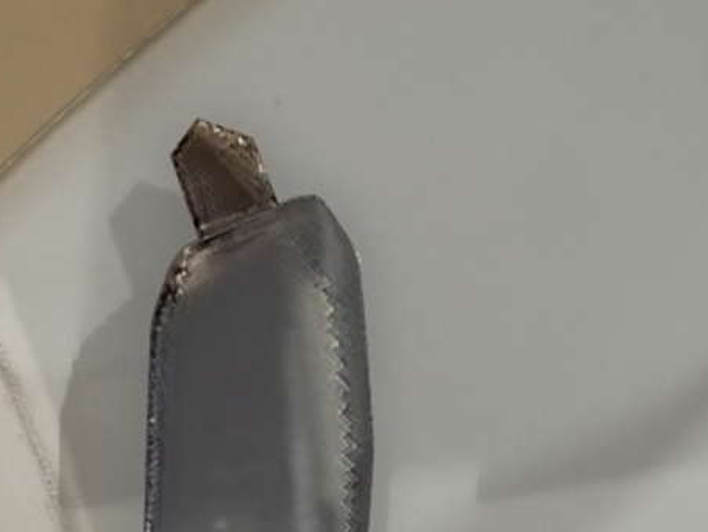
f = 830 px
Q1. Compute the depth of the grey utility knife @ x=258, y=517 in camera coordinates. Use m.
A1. I'd estimate 0.114 m.

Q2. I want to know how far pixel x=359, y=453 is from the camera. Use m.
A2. I'd estimate 0.116 m.

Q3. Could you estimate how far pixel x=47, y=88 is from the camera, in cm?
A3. It's roughly 11.7 cm from the lens.

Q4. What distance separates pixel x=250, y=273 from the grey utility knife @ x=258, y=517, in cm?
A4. The distance is about 3.5 cm.

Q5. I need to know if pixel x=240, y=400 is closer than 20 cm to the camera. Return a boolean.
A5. true

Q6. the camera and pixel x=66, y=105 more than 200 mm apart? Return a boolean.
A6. false

